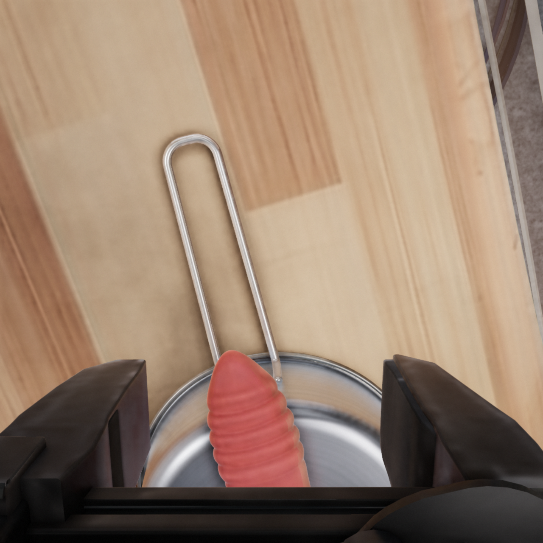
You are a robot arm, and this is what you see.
- which direction should the robot hand go, and how much, to face the point at (x=248, y=476) straight on
- 0.3 cm left and 2.8 cm down, then it's aligned.
- I need to line up with the point at (x=425, y=127). How far sideways?
- Looks like 4.9 cm right.
- Which way should you move, and how far in each direction, so you point directly at the point at (x=227, y=422)?
- Shift 0.9 cm left and 1.5 cm down.
- Self-check: in my camera frame, up or down to aim at the point at (x=425, y=127)?
- Up.
